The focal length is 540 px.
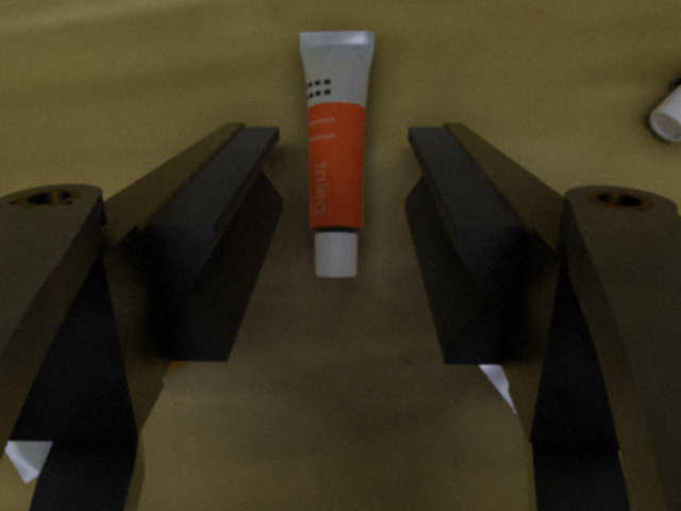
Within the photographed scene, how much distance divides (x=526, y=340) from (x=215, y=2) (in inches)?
5.13

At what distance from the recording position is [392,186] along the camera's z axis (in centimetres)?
14.5

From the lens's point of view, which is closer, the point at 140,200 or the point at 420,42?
the point at 140,200

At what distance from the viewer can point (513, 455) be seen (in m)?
0.14

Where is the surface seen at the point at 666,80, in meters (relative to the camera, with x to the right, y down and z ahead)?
(0.087, -0.047, 0.145)

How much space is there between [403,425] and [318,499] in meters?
0.03

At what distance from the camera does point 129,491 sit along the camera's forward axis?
2.15 inches

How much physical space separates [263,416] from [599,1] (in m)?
0.14

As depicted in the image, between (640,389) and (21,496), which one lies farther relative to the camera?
(21,496)

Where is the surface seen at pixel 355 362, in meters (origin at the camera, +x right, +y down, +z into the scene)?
(0.004, 0.028, 0.142)

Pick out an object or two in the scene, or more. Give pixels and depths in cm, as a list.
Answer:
- orange watercolor tube (343, 98): 13.5 cm

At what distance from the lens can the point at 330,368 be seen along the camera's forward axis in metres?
0.14

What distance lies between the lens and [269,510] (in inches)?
5.53

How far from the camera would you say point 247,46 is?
5.82 inches

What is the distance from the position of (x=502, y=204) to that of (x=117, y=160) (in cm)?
11.4

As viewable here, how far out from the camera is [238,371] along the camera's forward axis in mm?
143

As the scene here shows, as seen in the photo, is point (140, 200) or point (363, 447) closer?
point (140, 200)

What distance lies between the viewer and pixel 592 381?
0.06 metres
